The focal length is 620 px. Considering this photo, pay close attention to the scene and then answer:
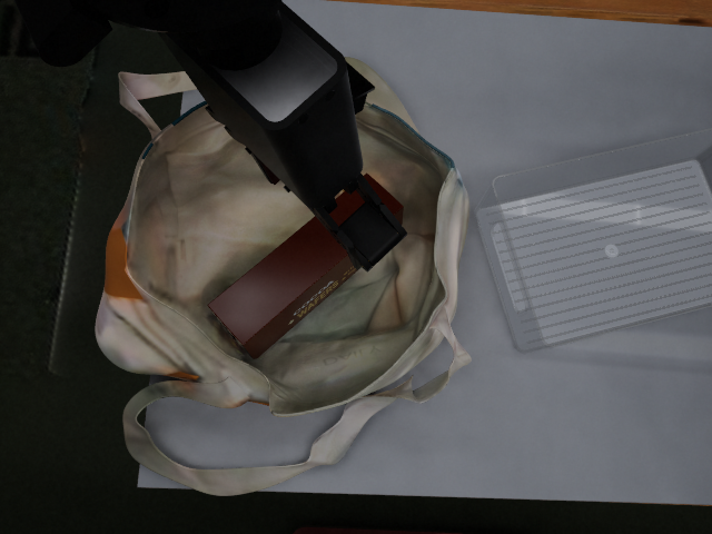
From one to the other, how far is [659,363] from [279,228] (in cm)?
38.4

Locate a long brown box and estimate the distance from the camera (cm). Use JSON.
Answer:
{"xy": [273, 315], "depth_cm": 50.3}

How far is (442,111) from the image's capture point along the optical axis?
2.105 ft

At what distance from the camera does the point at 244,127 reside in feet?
0.949

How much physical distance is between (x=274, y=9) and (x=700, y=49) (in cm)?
62.0

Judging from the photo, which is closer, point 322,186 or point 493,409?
point 322,186

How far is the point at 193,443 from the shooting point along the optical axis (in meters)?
0.551

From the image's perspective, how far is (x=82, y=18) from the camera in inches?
4.09

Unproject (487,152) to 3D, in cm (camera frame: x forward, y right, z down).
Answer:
(63.3, 13.5, -11.7)

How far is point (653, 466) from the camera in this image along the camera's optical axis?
567 millimetres

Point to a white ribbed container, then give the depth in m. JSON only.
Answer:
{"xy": [616, 257], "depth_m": 0.608}

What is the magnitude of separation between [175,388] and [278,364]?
88 millimetres

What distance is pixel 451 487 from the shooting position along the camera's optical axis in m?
0.553

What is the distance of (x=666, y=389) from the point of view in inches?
23.02

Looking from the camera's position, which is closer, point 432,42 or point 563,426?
point 563,426

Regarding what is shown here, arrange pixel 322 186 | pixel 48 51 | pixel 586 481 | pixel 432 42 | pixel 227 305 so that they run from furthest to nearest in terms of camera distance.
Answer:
pixel 432 42 > pixel 586 481 > pixel 227 305 > pixel 322 186 > pixel 48 51

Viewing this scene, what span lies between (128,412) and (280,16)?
39.6 cm

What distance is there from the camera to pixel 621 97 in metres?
0.657

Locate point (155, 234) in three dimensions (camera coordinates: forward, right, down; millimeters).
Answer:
(534, -173, -28)
